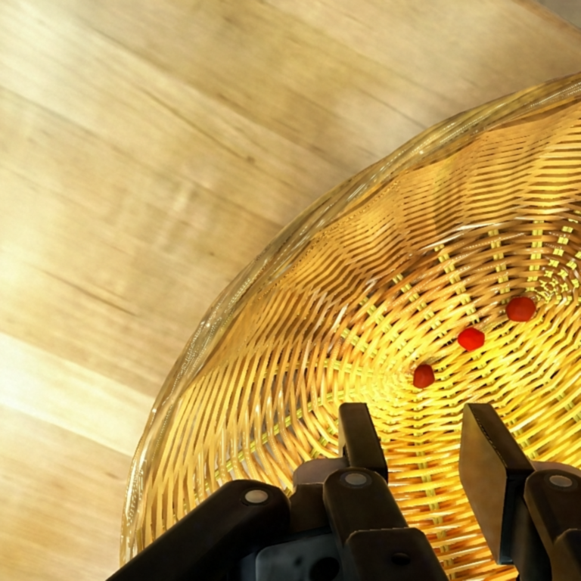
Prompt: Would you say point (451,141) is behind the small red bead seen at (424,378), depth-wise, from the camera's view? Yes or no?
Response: No

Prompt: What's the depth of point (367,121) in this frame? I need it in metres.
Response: 0.213 meters

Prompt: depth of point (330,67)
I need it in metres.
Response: 0.207 meters

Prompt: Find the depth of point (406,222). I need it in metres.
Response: 0.204 meters

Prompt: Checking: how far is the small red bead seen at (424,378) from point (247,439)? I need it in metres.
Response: 0.066 meters

